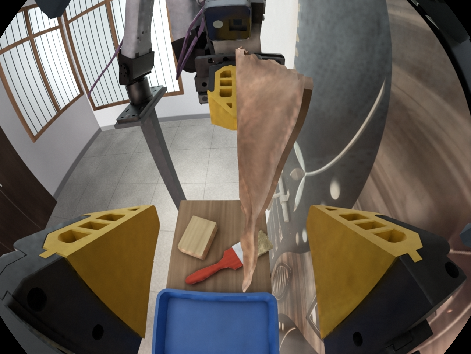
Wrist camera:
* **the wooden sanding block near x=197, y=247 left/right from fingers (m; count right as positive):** -0.080
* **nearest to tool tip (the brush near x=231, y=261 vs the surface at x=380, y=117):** surface at x=380, y=117
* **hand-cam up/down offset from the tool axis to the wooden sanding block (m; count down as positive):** 0.247
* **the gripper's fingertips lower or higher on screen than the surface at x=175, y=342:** higher
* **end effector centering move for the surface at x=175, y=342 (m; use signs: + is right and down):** -0.118, 0.353
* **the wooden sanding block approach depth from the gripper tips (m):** 0.197
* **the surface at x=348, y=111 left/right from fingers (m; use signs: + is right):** 0.169
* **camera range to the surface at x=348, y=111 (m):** 0.234
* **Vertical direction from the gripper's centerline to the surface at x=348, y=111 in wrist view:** up
